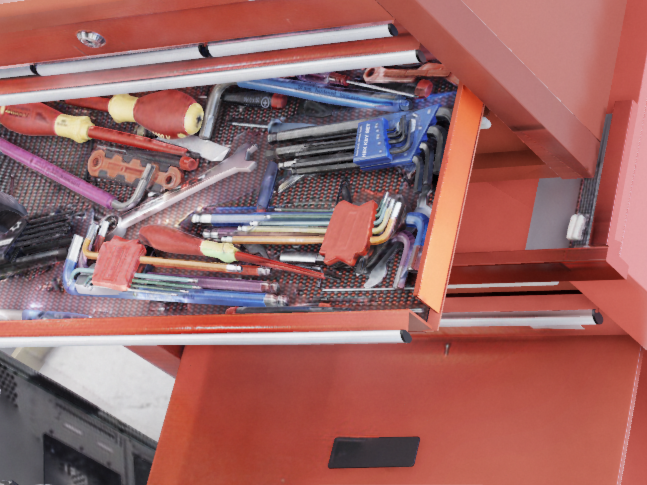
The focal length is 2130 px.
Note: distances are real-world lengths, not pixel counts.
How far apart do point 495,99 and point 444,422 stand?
39.0 centimetres

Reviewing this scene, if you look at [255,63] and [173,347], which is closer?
[255,63]

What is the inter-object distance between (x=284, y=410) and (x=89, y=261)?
0.30 m

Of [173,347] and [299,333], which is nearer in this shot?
[299,333]

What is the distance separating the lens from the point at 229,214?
1621 mm

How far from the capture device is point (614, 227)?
157.8cm

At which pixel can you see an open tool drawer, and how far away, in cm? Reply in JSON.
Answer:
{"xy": [168, 331], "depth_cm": 157.8}

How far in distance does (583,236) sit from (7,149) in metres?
0.51

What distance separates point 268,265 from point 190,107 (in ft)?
0.58

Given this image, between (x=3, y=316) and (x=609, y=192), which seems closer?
(x=609, y=192)

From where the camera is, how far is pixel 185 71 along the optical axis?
1.60 meters

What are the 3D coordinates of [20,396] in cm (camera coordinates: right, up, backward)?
(-33.7, -17.1, -237.4)

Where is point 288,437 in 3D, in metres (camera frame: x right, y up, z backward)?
(-0.031, -0.174, -1.905)

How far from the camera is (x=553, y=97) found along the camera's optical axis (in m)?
1.56

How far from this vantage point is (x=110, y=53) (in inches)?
62.72

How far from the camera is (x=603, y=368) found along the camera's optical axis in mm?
1753

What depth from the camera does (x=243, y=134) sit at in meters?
1.67

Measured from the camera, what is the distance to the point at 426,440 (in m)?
1.82
